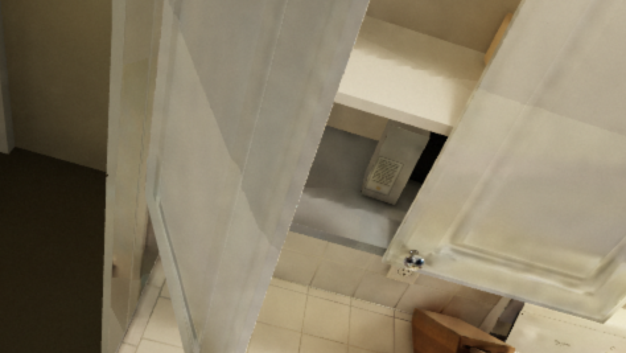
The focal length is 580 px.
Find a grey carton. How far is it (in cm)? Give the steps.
Pixel: (402, 142)
Endpoints: (373, 152), (413, 170)
Size in pixels = √((413 − 373)² + (170 − 152)²) = 44 px
Actual size ≈ 7.2 cm
Depth = focal length × actual size / size in pixels = 580 × 7.2 / 44 = 94.9 cm
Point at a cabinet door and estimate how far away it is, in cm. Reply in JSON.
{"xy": [241, 101], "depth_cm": 43.4}
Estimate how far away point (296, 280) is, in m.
1.404
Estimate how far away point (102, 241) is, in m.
2.466
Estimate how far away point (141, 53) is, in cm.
104.1
